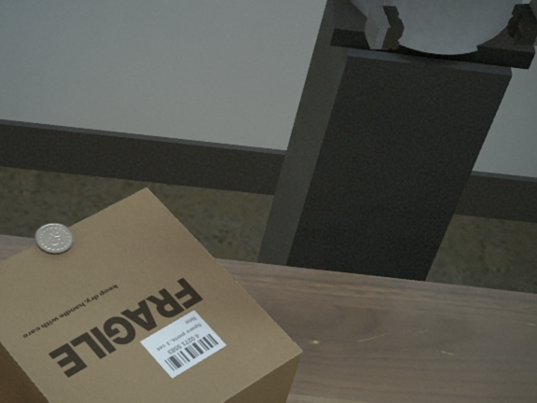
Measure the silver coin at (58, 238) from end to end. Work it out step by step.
True span ≈ 2.4 cm
Endpoints: (34, 238), (73, 238)
Span in the image = 73 − 34 = 39 px
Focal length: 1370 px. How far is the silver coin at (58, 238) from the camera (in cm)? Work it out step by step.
Depth = focal length × true span ÷ span in the image = 1370 × 2.4 ÷ 39 = 84.3 cm
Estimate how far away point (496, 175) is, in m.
2.153
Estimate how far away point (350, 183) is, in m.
1.252
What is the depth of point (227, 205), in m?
2.161
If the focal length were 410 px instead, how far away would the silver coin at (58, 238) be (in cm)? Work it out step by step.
Depth = focal length × true span ÷ span in the image = 410 × 2.4 ÷ 39 = 25.2 cm
